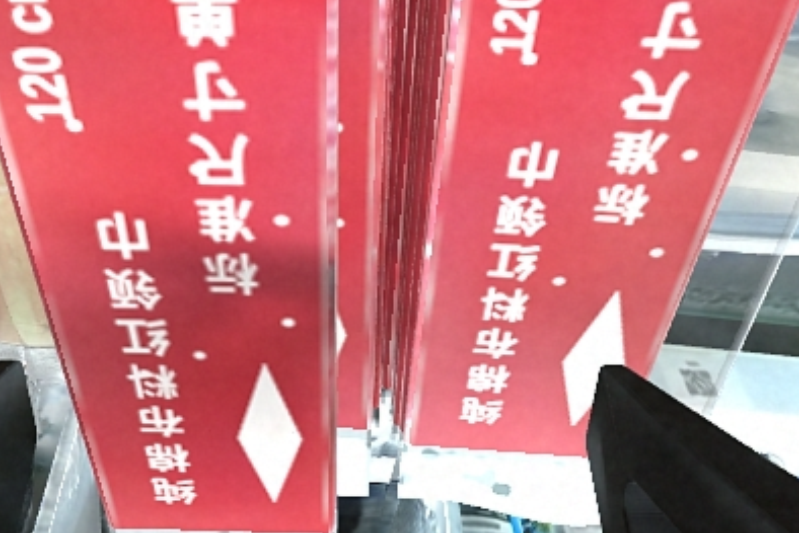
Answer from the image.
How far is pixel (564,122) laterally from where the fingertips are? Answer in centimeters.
right by 4.9
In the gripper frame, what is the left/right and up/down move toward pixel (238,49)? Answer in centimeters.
left by 1.2 / up by 3.2
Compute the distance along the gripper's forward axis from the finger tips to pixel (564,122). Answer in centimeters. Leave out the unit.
7.2
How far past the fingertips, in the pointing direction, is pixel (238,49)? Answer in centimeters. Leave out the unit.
4.6
